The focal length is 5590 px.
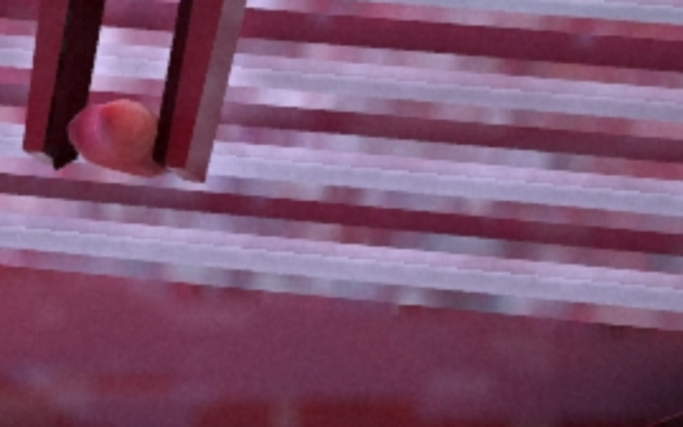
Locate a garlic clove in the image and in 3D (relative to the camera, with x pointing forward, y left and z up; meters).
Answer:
(100, 141), at (1.047, 0.045, 0.014)

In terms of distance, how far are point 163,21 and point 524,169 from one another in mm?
110

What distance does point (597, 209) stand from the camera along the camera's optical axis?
3.618 feet

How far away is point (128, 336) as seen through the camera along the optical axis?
1.109 meters

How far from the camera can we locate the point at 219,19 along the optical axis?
105.4 cm

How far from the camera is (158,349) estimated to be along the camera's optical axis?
3.637ft

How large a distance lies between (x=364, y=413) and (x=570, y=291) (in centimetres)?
4.7

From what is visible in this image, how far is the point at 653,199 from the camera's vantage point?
1119mm

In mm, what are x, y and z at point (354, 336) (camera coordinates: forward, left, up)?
(1090, -2, -24)

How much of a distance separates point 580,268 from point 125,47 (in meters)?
0.140

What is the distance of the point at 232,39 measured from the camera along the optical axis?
1.063 meters

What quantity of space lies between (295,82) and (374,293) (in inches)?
4.02

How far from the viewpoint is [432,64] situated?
1.157 metres

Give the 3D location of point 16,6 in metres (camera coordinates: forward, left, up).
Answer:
(1.205, 0.070, 0.045)

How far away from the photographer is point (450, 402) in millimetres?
1091
